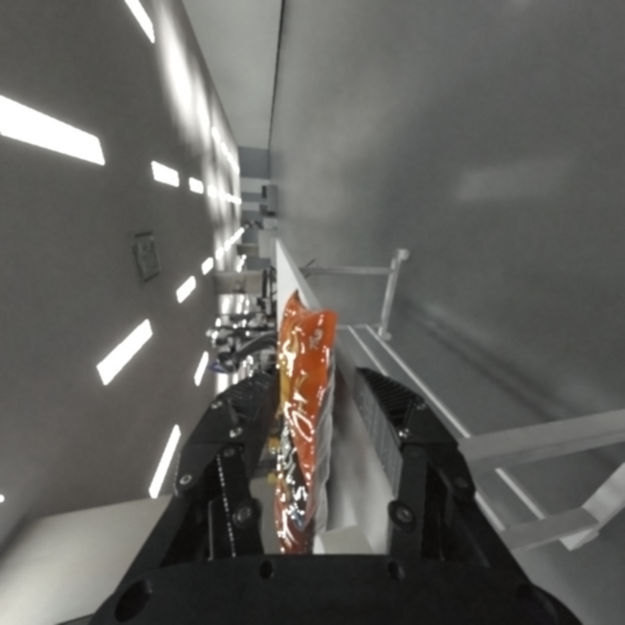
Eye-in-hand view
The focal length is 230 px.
Operator: Find the depth of the orange snack bag at (312, 356).
A) 0.084 metres
B) 0.119 metres
C) 0.169 metres
D) 0.059 metres
Robot: C
Operator: Ranking the spot at pixel (433, 394) and the spot at pixel (555, 224) by distance from the camera, which comes out farther?
A) the spot at pixel (433, 394)
B) the spot at pixel (555, 224)
Robot: A
Operator: Range to the spot at pixel (175, 555)?
A) 0.064 metres
B) 0.022 metres
C) 0.013 metres
D) 0.038 metres
Robot: A
